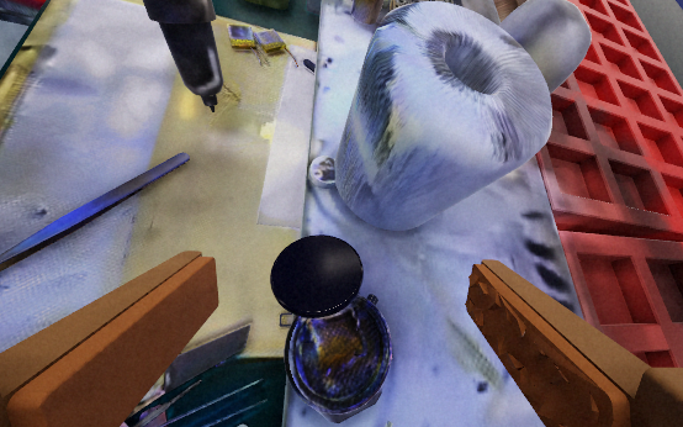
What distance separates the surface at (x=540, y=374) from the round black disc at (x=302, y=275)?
104 millimetres
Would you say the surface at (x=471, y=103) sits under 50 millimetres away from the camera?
No
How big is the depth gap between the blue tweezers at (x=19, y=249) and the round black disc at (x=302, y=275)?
47 millimetres
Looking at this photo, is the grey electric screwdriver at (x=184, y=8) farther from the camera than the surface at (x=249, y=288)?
No
